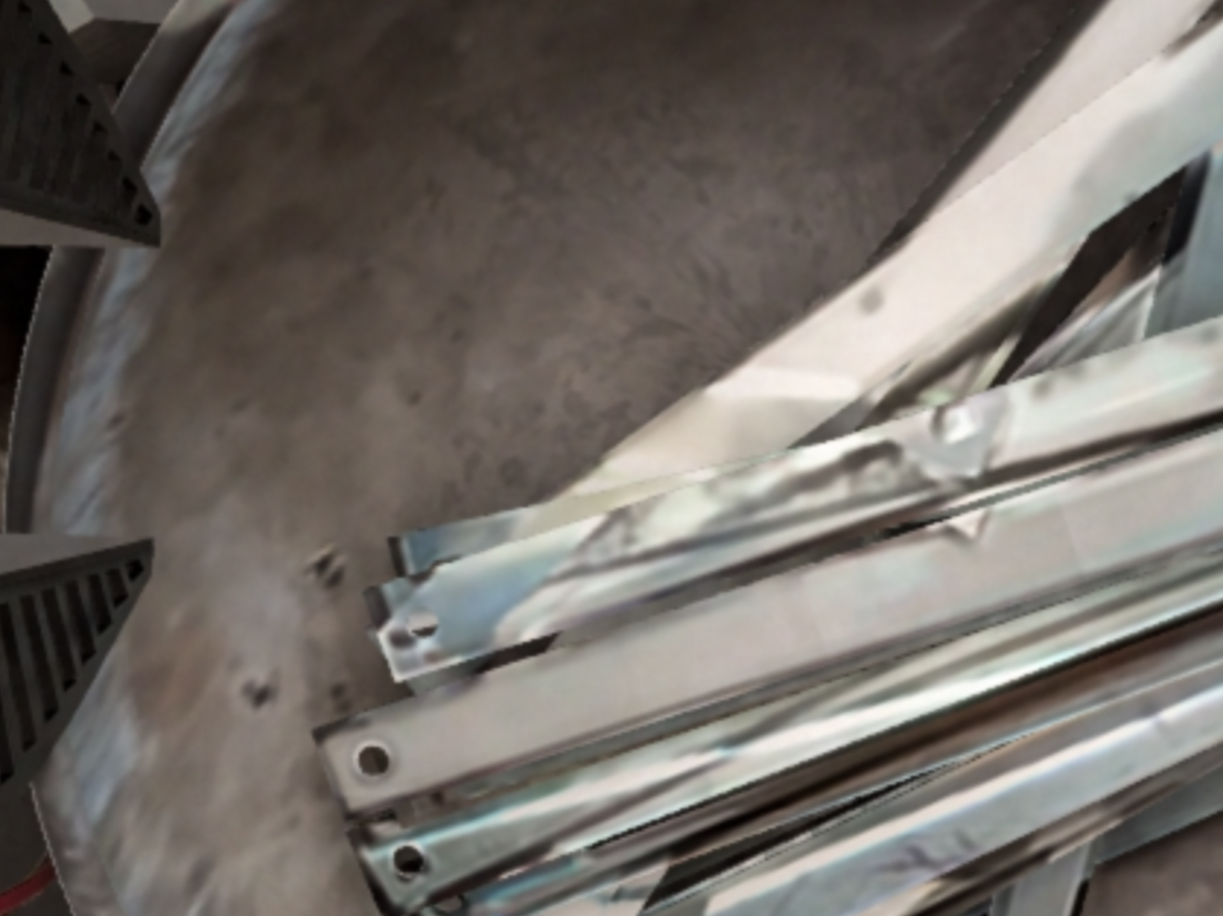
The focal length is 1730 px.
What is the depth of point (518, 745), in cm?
31.8
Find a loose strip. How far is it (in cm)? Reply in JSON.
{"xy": [888, 465], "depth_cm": 31.2}
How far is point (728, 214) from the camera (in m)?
0.355
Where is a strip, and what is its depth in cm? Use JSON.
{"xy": [783, 406], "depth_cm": 31.5}
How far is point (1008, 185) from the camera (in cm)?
30.7
